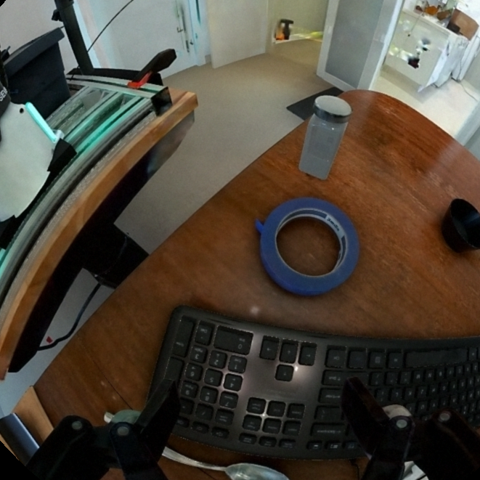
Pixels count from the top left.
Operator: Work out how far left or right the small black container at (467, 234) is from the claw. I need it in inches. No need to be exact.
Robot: right: 14
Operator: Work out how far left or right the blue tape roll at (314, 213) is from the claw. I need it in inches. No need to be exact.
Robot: right: 3
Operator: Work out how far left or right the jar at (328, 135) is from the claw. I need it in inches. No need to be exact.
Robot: right: 3
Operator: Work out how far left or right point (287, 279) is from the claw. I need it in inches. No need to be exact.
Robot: right: 1
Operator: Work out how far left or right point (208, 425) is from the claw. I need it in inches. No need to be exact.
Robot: left: 2
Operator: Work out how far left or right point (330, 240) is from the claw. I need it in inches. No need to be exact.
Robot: right: 3
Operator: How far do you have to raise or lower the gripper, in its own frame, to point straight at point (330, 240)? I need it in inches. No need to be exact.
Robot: up: 3
